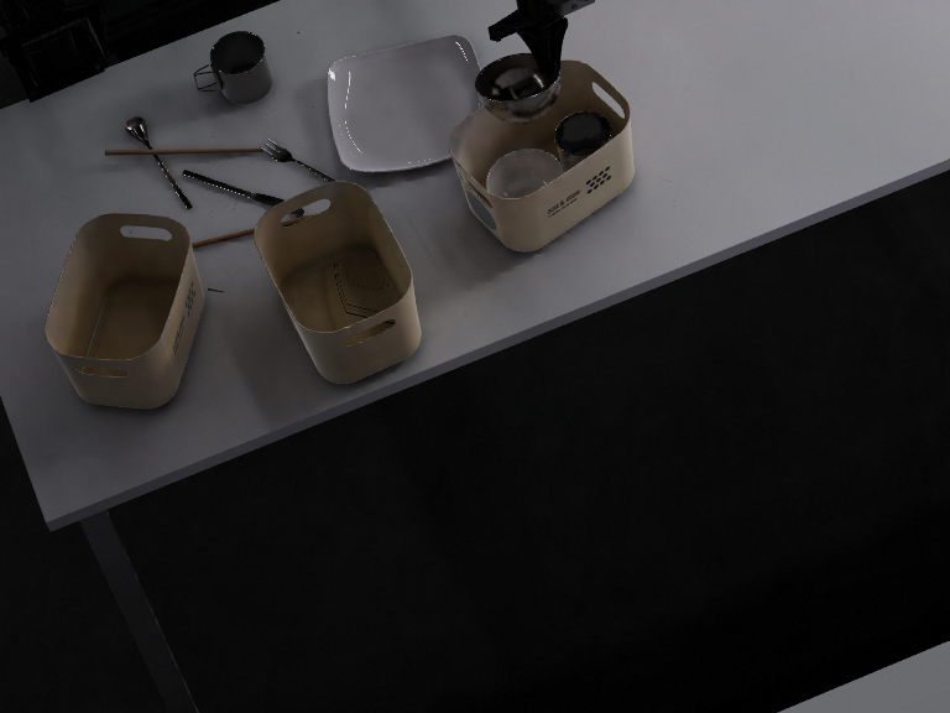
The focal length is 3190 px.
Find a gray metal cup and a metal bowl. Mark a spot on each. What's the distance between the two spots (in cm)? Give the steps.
Gray metal cup: pixel (248, 66), depth ~ 483.1 cm
Metal bowl: pixel (522, 82), depth ~ 450.1 cm
Gap in the image plane ~ 41.4 cm
Depth gap = 483.1 - 450.1 = 33.0 cm
Straight-line distance = sqrt(gap in the image plane**2 + depth gap**2) = sqrt(41.4**2 + 33.0**2) = 52.9 cm
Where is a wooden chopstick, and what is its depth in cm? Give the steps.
Location: (165, 152)
Edge pixels: (105, 152), (262, 149)
Span in pixels = sqrt((262 - 105)**2 + (152 - 149)**2) = 157 px
Actual span ~ 23.5 cm
Depth = focal length * actual span / span in pixels = 3190 * 23.5 / 157 = 477.5 cm
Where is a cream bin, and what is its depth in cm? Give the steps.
Location: (349, 338)
Edge pixels: (300, 193), (388, 367)
Span in pixels = sqrt((388 - 300)**2 + (367 - 193)**2) = 195 px
Actual span ~ 27.9 cm
Depth = focal length * actual span / span in pixels = 3190 * 27.9 / 195 = 456.4 cm
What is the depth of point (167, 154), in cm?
474.2
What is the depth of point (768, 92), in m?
4.657
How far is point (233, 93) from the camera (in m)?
4.771
